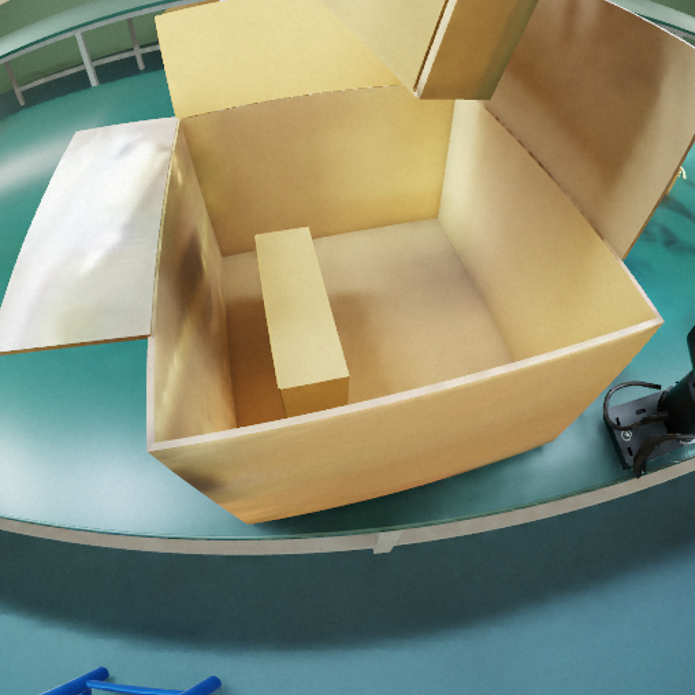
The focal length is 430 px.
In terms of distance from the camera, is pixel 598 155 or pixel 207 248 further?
pixel 207 248

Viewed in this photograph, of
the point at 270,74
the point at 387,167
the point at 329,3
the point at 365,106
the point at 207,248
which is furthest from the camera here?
the point at 387,167

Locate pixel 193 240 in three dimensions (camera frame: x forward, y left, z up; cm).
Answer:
(38.2, 14.6, 9.9)

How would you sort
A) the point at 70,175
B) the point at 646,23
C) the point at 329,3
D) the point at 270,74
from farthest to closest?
the point at 270,74 > the point at 70,175 > the point at 329,3 > the point at 646,23

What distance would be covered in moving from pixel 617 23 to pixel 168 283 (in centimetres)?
34.3

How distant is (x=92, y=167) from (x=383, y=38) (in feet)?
0.893

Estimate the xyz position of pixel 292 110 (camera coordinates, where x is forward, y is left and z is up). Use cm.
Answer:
(39.7, 5.9, 24.4)

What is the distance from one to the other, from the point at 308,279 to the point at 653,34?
12.94 inches

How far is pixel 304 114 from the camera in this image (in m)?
0.405

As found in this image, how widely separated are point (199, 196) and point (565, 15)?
0.397 meters

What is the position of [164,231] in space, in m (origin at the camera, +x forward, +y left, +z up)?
(0.285, 0.132, 0.081)

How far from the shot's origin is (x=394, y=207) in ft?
1.787

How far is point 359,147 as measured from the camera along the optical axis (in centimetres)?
45.5

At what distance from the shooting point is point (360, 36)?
8.78 inches

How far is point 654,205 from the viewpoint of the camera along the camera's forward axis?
0.208 m

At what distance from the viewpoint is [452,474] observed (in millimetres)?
384

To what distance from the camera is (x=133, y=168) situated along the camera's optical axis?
316mm

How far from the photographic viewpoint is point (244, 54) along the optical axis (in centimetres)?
34.2

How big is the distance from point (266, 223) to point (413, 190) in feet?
0.637

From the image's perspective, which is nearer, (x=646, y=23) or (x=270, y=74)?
(x=646, y=23)

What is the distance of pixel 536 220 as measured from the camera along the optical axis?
34.2 centimetres

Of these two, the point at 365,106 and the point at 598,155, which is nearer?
the point at 598,155

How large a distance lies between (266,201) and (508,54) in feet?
1.169
